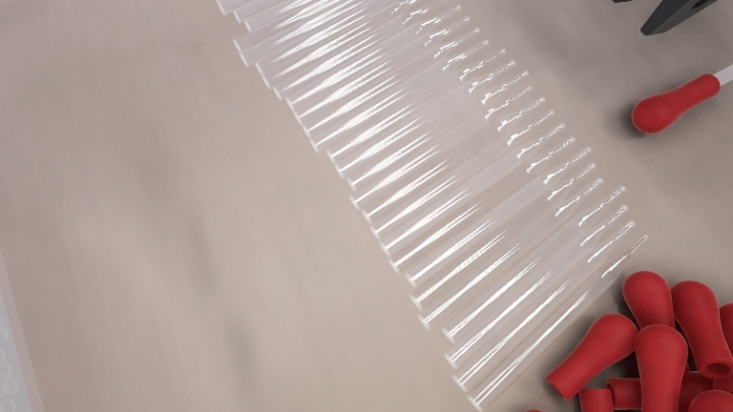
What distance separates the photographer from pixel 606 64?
21.6 centimetres

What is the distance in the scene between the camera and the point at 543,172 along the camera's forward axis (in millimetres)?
203

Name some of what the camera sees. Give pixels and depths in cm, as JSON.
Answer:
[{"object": "loose red bulb", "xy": [664, 360], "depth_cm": 15.4}, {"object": "dropper", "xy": [648, 113], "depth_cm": 19.2}, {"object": "glass tube", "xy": [414, 202], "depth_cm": 19.5}]

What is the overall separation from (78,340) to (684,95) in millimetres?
274

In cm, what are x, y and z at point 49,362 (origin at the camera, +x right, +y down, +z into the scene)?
(-13.3, 6.6, 19.7)

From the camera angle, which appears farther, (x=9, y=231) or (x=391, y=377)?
(x=9, y=231)

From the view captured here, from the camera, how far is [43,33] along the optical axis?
251mm

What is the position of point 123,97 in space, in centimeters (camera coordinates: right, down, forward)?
(-12.1, -5.4, 23.4)

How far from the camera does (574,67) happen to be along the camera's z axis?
0.710 feet

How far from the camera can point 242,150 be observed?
21.9cm

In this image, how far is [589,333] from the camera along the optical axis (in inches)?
6.80

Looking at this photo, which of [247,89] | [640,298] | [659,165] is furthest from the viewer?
[247,89]

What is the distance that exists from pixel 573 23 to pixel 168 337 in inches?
9.13

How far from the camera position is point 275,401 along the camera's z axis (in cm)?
18.4

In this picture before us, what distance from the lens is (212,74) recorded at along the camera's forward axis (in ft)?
0.765

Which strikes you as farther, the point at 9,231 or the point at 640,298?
the point at 9,231

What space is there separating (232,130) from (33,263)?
10.7cm

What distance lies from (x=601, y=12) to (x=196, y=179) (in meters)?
0.207
